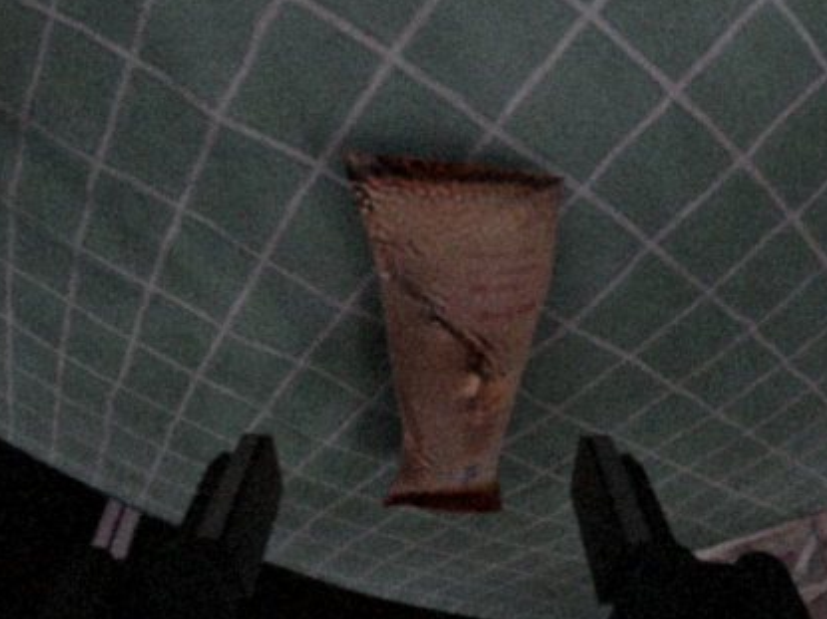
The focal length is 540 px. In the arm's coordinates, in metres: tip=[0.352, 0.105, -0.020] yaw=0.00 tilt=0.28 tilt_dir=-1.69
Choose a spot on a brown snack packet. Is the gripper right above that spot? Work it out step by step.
Brown snack packet: pixel (443, 287)
Where the gripper would land: (434, 305)
Error right in the image ≈ 0.003 m
Error up in the image ≈ 0.007 m
Image right, in the arm's axes = (cos(yaw), sin(yaw)) = (cos(0.00), sin(0.00)) = (1.000, 0.000)
Image up, in the arm's axes = (-sin(yaw), cos(yaw)) = (0.000, 1.000)
Move = error right × image right + error up × image up = 0.003 × (1.000, 0.000) + 0.007 × (0.000, 1.000) = (0.003, 0.007) m
New position = tip + move = (0.352, 0.105) + (0.003, 0.007) = (0.355, 0.112) m
Length of the move = √(0.003² + 0.007²) = 0.008 m
Lined up (within 0.02 m)? 0.008 < 0.02, so yes
